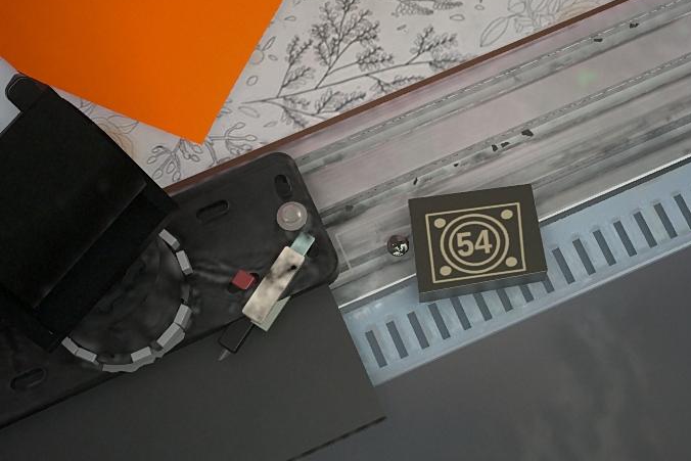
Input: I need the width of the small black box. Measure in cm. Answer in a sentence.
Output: The physical width of the small black box comes out to 6.0 cm.
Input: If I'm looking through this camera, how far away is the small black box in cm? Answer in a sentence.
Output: By my estimate, the small black box is 62.8 cm from the camera.
